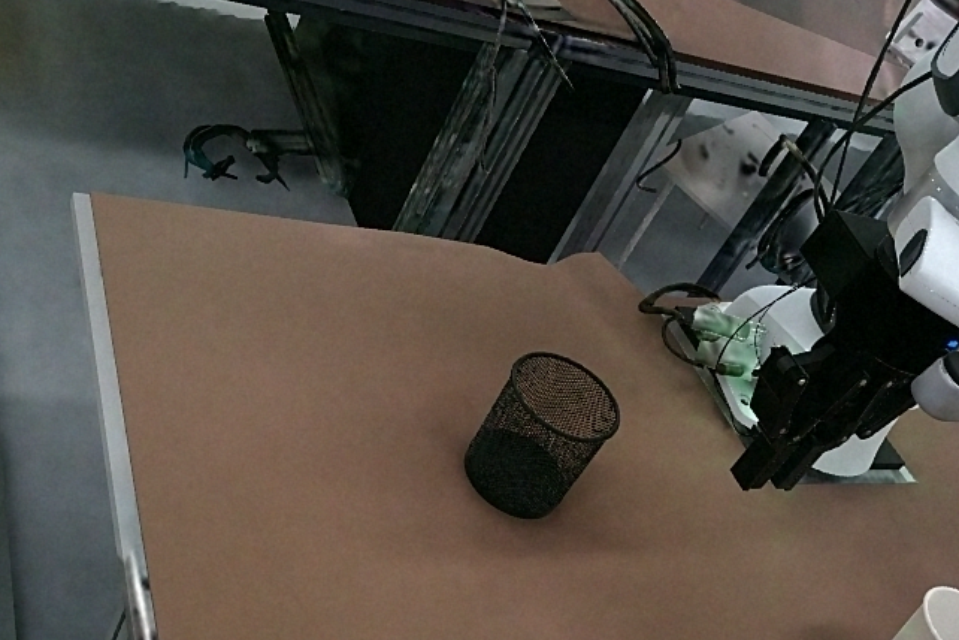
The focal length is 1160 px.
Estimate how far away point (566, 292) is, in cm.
114.8
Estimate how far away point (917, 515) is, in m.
1.100
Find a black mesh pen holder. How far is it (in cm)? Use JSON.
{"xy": [514, 491], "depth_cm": 89.8}
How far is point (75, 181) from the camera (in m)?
2.189
